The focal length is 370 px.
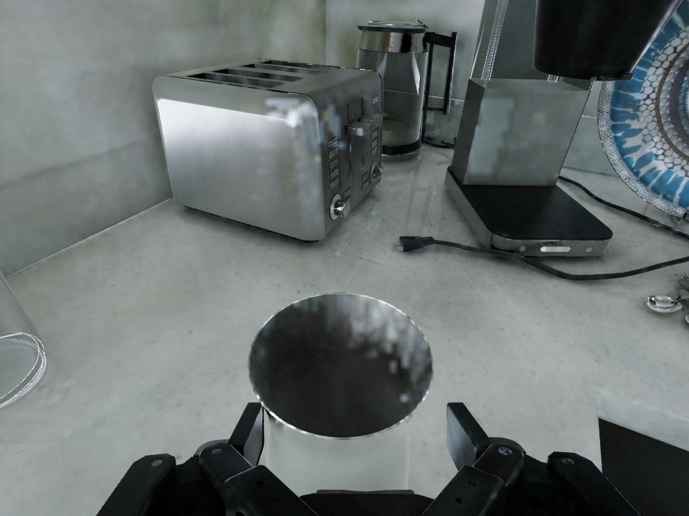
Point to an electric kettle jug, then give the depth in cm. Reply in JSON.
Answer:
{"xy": [405, 101], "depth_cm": 75.9}

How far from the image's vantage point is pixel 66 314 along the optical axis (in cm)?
40.5

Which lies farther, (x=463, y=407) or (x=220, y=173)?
(x=220, y=173)

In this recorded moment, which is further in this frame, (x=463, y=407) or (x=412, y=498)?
(x=463, y=407)

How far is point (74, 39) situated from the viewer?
0.45 m

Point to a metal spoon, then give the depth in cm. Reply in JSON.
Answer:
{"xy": [667, 307], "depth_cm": 43.8}

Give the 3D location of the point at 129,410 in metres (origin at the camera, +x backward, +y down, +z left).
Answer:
(-0.314, 0.128, 0.181)

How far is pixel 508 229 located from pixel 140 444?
0.48m

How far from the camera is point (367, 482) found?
0.17 meters

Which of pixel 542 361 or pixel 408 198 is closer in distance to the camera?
pixel 542 361

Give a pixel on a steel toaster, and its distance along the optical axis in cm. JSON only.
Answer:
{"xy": [242, 128], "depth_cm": 46.3}

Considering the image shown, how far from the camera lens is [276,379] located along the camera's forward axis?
0.19 meters

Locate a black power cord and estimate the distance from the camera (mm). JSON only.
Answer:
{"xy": [410, 242], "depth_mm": 521}

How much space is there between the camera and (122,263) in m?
0.48

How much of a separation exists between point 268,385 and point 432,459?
176mm

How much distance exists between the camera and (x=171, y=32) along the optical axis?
556mm

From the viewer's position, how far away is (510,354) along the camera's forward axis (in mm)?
377

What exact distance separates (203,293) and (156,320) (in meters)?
0.06

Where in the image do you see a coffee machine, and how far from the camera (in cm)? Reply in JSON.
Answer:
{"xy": [506, 148], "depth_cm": 59.8}

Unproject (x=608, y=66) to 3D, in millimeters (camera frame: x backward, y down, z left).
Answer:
(-408, -209, -289)

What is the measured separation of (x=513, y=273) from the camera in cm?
49.2

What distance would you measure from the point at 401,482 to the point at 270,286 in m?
0.30
